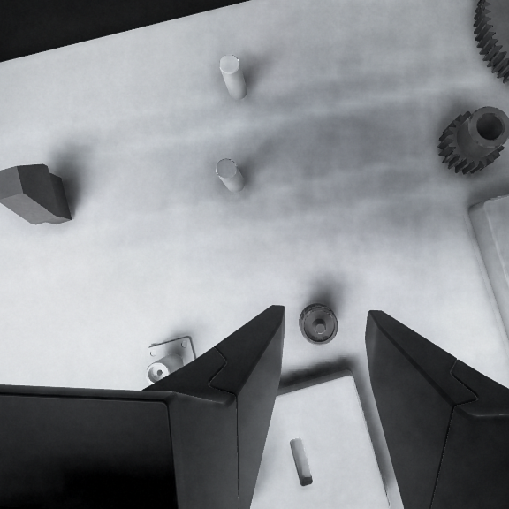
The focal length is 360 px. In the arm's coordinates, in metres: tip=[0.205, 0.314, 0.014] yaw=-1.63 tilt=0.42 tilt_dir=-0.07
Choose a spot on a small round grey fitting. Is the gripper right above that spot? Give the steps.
Small round grey fitting: at (319, 320)
Where the gripper would land: (321, 318)
Offset right in the image ≈ -0.001 m
Offset up in the image ≈ 0.000 m
Image right, in the arm's axes = (cos(yaw), sin(yaw)) = (cos(-1.63), sin(-1.63)) = (-0.059, -0.998)
Image up, in the arm's axes = (-sin(yaw), cos(yaw)) = (0.998, -0.059)
Move = offset right × image right + offset up × image up = -0.001 × (-0.059, -0.998) + 0.000 × (0.998, -0.059) = (0.000, 0.001) m
Target = tip + move = (0.205, 0.314) + (0.000, 0.001) = (0.205, 0.315) m
Distance to move = √(0.000² + 0.001²) = 0.001 m
Lined up (within 0.02 m)? 0.001 < 0.02, so yes
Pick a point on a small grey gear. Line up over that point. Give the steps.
Small grey gear: at (473, 136)
Where the gripper would land: (321, 318)
Offset right in the image ≈ 0.052 m
Offset up in the image ≈ 0.068 m
Image right, in the arm's axes = (cos(yaw), sin(yaw)) = (cos(-1.63), sin(-1.63)) = (-0.059, -0.998)
Image up, in the arm's axes = (-sin(yaw), cos(yaw)) = (0.998, -0.059)
Move = offset right × image right + offset up × image up = 0.052 × (-0.059, -0.998) + 0.068 × (0.998, -0.059) = (0.065, -0.056) m
Target = tip + move = (0.205, 0.314) + (0.065, -0.056) = (0.270, 0.258) m
Distance to move = √(0.065² + (-0.056)²) = 0.086 m
Lined up before moving (within 0.02 m)? 0.086 ≥ 0.02, so no
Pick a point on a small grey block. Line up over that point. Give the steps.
Small grey block: at (23, 198)
Where the gripper would land: (321, 318)
Offset right in the image ≈ -0.103 m
Offset up in the image ≈ 0.037 m
Image right, in the arm's axes = (cos(yaw), sin(yaw)) = (cos(-1.63), sin(-1.63)) = (-0.059, -0.998)
Image up, in the arm's axes = (-sin(yaw), cos(yaw)) = (0.998, -0.059)
Move = offset right × image right + offset up × image up = -0.103 × (-0.059, -0.998) + 0.037 × (0.998, -0.059) = (0.043, 0.101) m
Target = tip + move = (0.205, 0.314) + (0.043, 0.101) = (0.248, 0.415) m
Distance to move = √(0.043² + 0.101²) = 0.110 m
Lined up before moving (within 0.02 m)? 0.110 ≥ 0.02, so no
